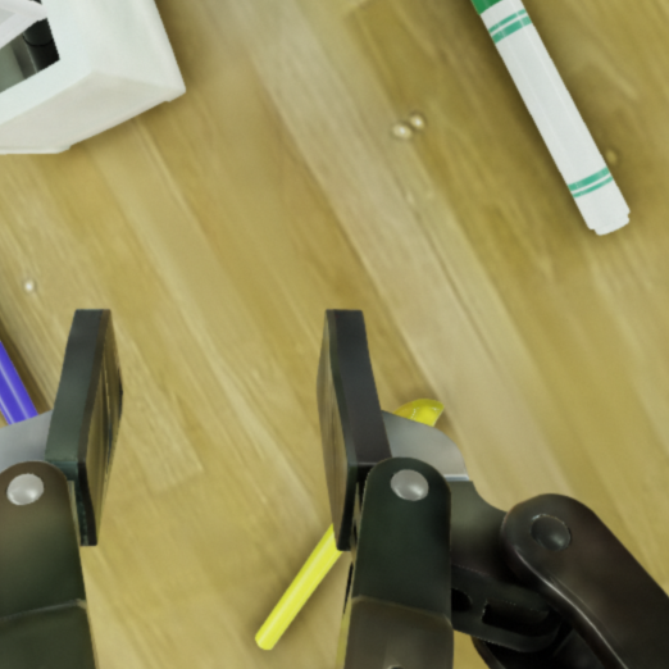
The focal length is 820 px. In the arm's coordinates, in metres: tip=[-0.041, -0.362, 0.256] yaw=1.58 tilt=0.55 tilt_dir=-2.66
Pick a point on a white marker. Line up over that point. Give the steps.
White marker: pixel (583, 158)
Spot straight below the gripper: (340, 237)
Gap right in the image ~ 0.087 m
Gap up in the image ~ 0.033 m
Image right, in the arm's axes = (cos(yaw), sin(yaw)) = (cos(1.58), sin(1.58)) = (-0.009, 1.000)
Image up, in the arm's axes = (-sin(yaw), cos(yaw)) = (-1.000, -0.009)
Move = gap right * image right + gap up * image up = 0.087 * (-0.009, 1.000) + 0.033 * (-1.000, -0.009) = (-0.034, 0.087) m
Goal = tip + move = (-0.041, -0.362) + (-0.034, 0.087) = (-0.075, -0.275) m
Distance to move = sqrt((-0.034)**2 + 0.087**2) = 0.093 m
Lined up already (within 0.02 m)? 0.093 >= 0.02, so no
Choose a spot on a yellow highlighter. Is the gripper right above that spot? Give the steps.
Yellow highlighter: pixel (308, 583)
Spot straight below the gripper: (340, 237)
Gap right in the image ~ -0.008 m
Gap up in the image ~ -0.150 m
Image right, in the arm's axes = (cos(yaw), sin(yaw)) = (cos(1.58), sin(1.58)) = (-0.009, 1.000)
Image up, in the arm's axes = (-sin(yaw), cos(yaw)) = (-1.000, -0.009)
Move = gap right * image right + gap up * image up = -0.008 * (-0.009, 1.000) + (-0.150) * (-1.000, -0.009) = (0.150, -0.007) m
Goal = tip + move = (-0.041, -0.362) + (0.150, -0.007) = (0.109, -0.369) m
Distance to move = sqrt(0.150**2 + (-0.007)**2) = 0.150 m
Lined up (within 0.02 m)? 0.150 >= 0.02, so no
